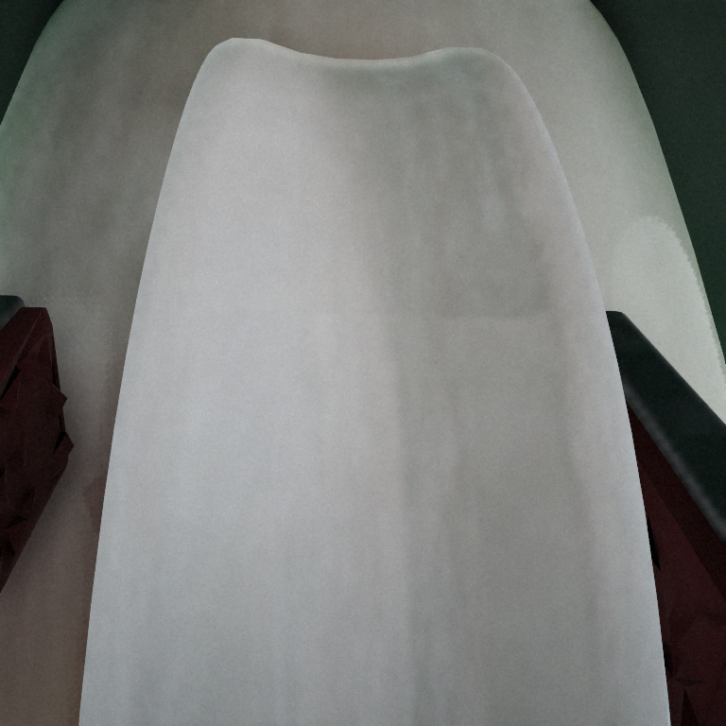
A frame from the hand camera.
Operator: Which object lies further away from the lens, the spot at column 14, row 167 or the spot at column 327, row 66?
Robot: the spot at column 14, row 167
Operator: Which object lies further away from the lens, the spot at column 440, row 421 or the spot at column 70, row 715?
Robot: the spot at column 70, row 715
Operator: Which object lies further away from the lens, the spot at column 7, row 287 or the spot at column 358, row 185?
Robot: the spot at column 7, row 287
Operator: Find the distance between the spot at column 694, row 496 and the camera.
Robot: 4.9 cm
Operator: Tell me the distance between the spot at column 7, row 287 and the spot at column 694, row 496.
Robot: 8.9 cm
